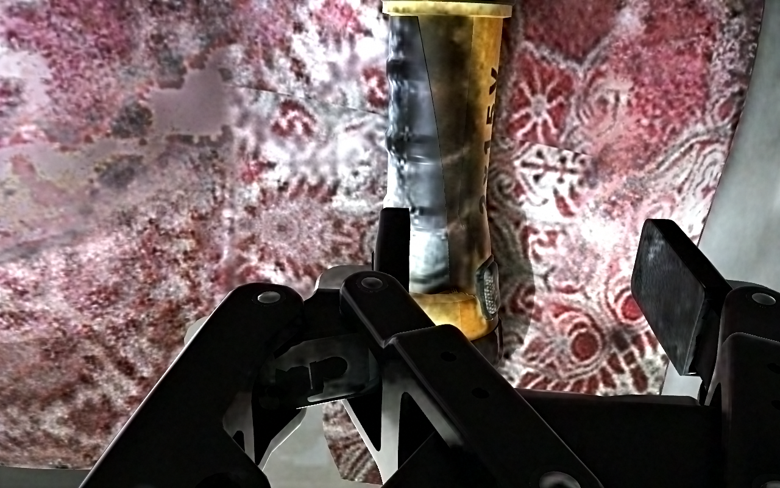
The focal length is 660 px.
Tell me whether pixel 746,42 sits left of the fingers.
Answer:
no
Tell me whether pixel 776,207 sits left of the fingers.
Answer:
no
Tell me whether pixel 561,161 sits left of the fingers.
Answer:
no
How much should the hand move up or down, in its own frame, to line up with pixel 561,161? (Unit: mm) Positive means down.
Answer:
18
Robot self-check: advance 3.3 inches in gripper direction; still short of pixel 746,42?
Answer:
yes
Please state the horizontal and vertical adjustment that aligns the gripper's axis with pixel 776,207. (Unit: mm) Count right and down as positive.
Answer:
[149, 49]
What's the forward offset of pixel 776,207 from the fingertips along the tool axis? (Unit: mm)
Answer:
139
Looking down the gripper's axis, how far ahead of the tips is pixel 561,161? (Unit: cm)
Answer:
11.5
